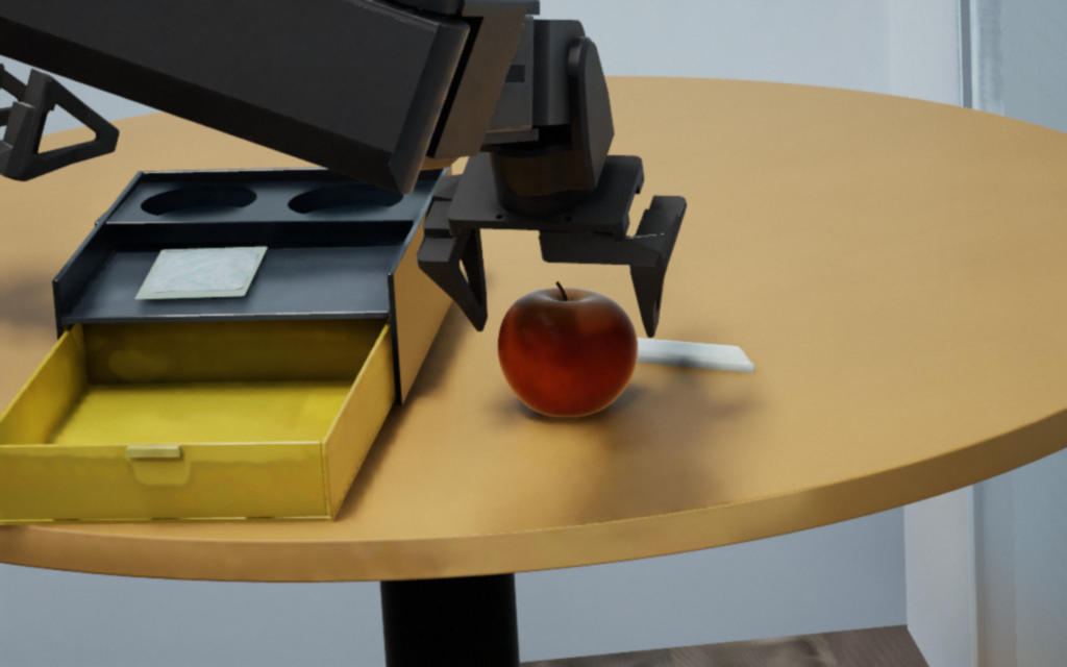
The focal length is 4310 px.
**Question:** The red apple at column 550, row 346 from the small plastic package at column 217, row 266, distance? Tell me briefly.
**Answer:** The distance is about 0.24m.

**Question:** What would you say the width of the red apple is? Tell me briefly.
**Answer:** Best guess: 0.08m.

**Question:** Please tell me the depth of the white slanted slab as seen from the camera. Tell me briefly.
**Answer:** Roughly 2.57m.

